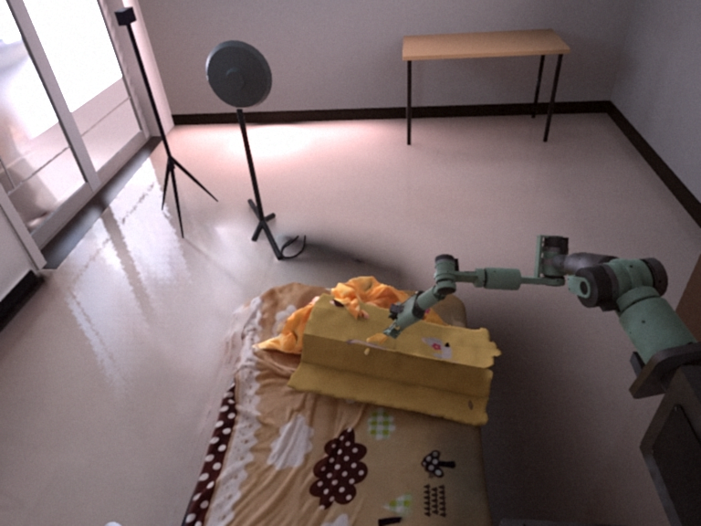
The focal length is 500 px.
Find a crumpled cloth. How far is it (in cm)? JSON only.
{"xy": [346, 300], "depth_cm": 195.6}
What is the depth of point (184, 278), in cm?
295.9
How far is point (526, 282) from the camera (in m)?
1.390
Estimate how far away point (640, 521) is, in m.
1.708
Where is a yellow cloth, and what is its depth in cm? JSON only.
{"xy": [339, 346], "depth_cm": 183.5}
